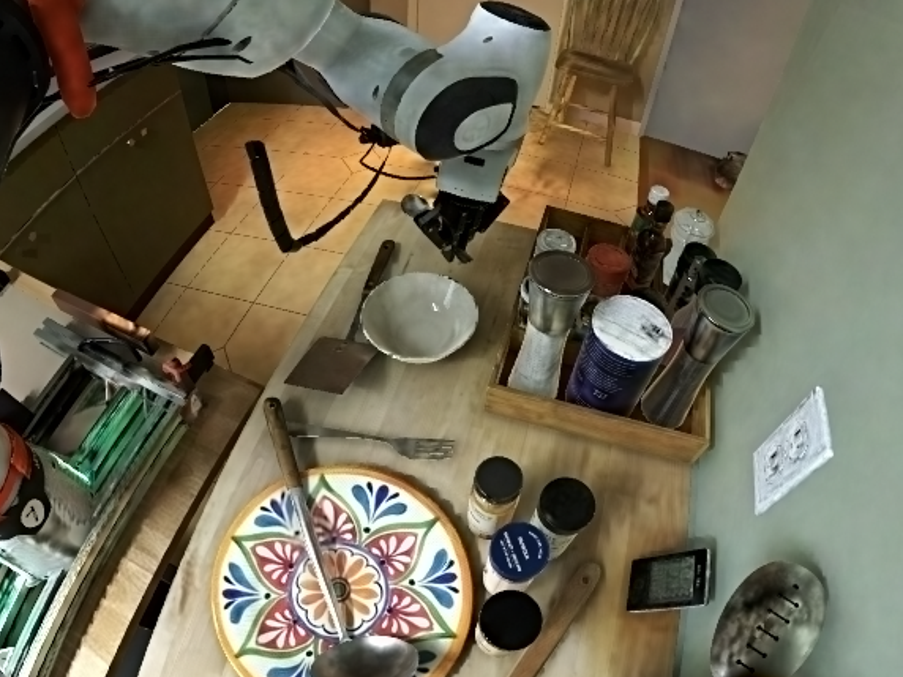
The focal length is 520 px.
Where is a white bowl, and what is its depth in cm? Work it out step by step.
Pixel: (422, 316)
Opposite edges: (359, 317), (478, 317)
Size in pixels = 478 - 359 = 119 px
True size ≈ 14.5 cm
Depth = focal length · true size / size in pixels = 520 · 14.5 / 119 = 63.4 cm
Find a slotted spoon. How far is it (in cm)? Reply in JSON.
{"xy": [777, 597], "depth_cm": 26.9}
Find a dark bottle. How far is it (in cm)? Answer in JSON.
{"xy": [640, 275], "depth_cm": 71.1}
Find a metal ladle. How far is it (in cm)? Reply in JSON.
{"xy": [344, 665], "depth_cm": 41.9}
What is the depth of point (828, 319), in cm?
36.5
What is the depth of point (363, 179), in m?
2.38
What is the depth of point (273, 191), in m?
0.25
